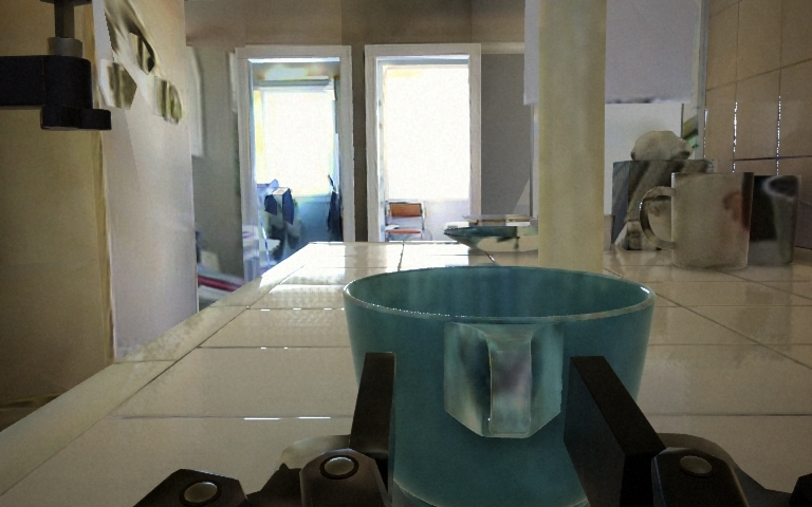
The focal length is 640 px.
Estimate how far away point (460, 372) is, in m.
0.16
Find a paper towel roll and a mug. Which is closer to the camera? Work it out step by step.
Paper towel roll: pixel (563, 228), depth ≈ 55.9 cm
Mug: pixel (714, 199), depth ≈ 66.9 cm
Compare the depths: 55.9 < 66.9
Closer to the camera: paper towel roll
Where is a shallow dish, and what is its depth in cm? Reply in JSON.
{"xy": [498, 243], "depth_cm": 83.9}
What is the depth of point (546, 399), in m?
0.16
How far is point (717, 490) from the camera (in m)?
0.09
